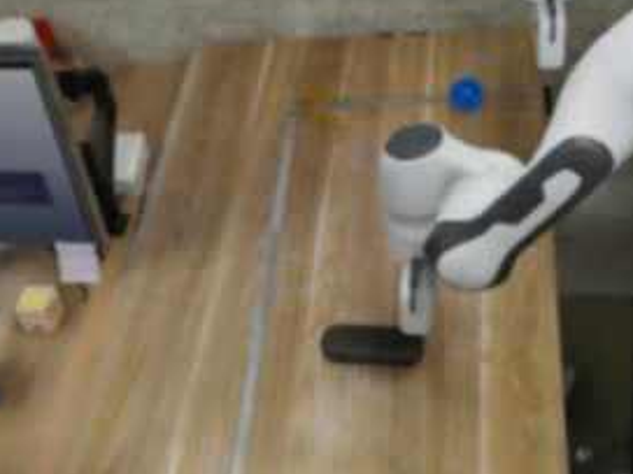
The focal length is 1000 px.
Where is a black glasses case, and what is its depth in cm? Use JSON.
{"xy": [385, 340], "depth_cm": 152.6}
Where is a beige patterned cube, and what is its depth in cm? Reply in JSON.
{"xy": [40, 303], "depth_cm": 171.3}
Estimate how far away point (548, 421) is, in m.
1.429
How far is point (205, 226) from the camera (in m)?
1.803
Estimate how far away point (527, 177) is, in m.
1.020
